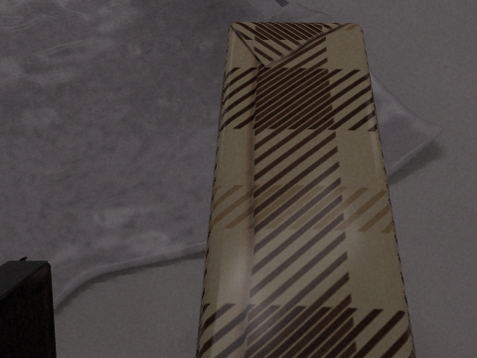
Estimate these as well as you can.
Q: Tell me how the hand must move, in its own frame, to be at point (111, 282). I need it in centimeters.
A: 6.3 cm to the left, then 2.8 cm down, then 10.0 cm forward
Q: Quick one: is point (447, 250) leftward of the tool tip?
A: no
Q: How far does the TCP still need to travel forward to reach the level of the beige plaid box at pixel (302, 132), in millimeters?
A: 10 mm
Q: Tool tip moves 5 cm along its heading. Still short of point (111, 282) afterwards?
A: yes
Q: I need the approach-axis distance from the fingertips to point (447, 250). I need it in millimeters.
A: 110 mm
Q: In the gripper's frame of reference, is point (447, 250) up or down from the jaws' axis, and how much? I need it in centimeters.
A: 1.9 cm down
